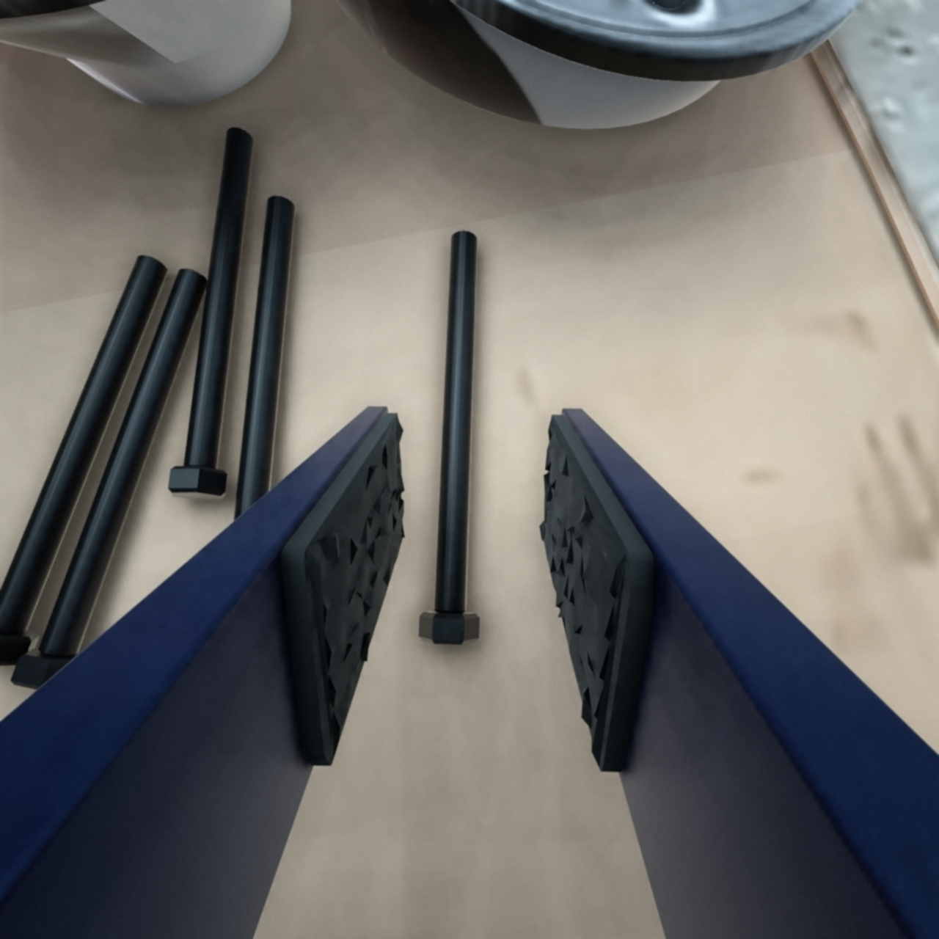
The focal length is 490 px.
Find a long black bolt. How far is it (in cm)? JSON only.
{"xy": [459, 393], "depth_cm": 11.4}
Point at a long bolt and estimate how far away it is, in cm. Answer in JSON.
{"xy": [259, 402], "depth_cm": 11.4}
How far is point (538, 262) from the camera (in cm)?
13.0
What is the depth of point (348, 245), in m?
0.132
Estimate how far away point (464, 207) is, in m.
0.133
